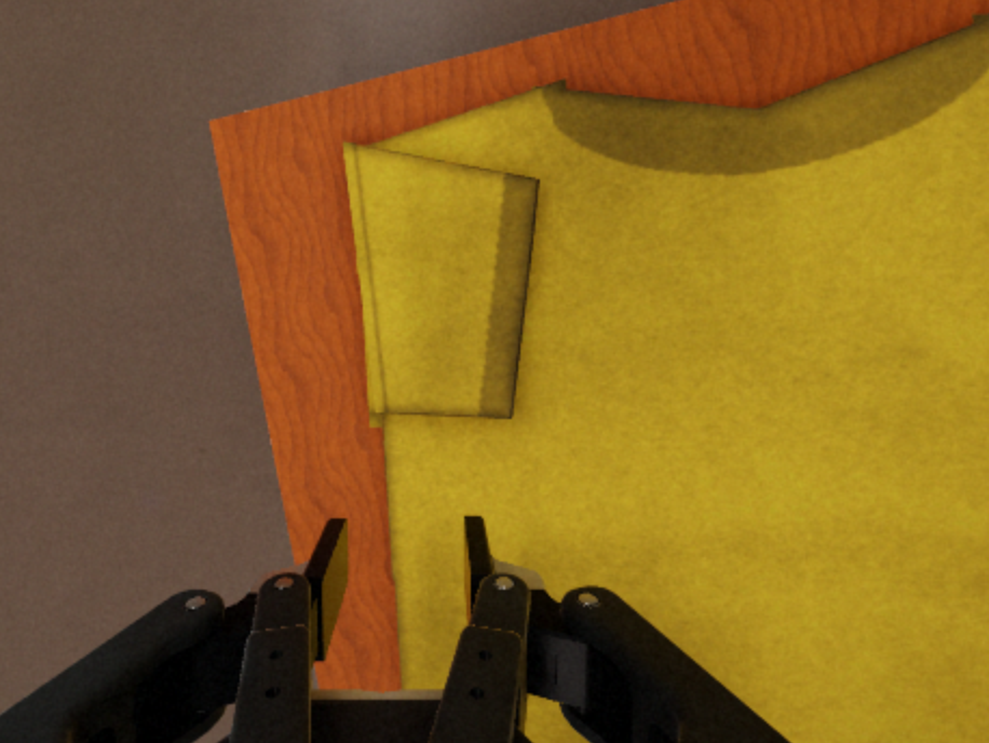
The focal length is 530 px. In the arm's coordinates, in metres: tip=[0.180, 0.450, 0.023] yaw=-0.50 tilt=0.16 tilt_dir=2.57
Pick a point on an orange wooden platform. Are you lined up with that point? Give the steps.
Orange wooden platform: pixel (307, 353)
Going straight down, the gripper lands at: (435, 476)
Error right in the image ≈ -0.059 m
Error up in the image ≈ 0.052 m
Image right, in the arm's axes = (cos(yaw), sin(yaw)) = (cos(-0.50), sin(-0.50)) = (0.878, -0.479)
Image up, in the arm's axes = (-sin(yaw), cos(yaw)) = (0.479, 0.878)
Move = error right × image right + error up × image up = -0.059 × (0.878, -0.479) + 0.052 × (0.479, 0.878) = (-0.027, 0.074) m
New position = tip + move = (0.180, 0.450) + (-0.027, 0.074) = (0.153, 0.524) m
Distance to move = √((-0.027)² + 0.074²) = 0.079 m
Lined up (within 0.02 m)? 0.079 ≥ 0.02, so no
